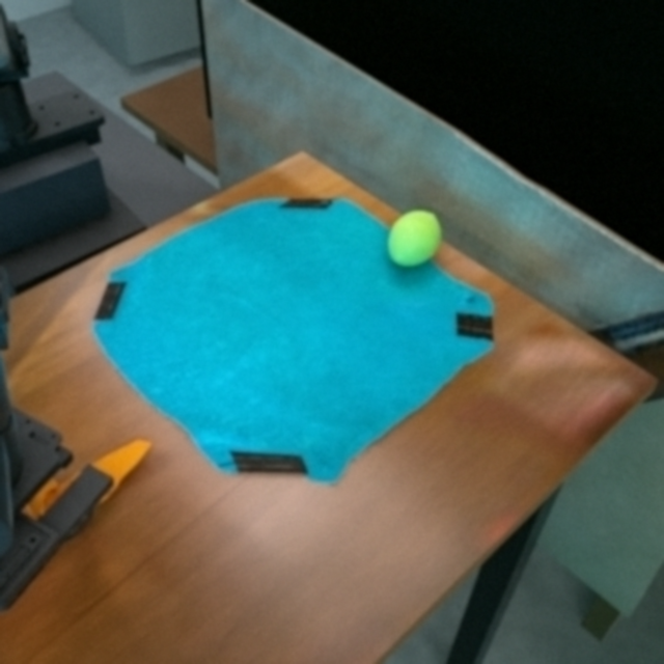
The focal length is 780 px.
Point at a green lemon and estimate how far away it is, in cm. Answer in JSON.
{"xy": [420, 239], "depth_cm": 74.2}
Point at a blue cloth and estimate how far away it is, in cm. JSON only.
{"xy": [226, 291], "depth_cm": 74.4}
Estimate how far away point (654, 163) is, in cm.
80.1
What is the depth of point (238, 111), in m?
1.030
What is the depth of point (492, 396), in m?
0.668
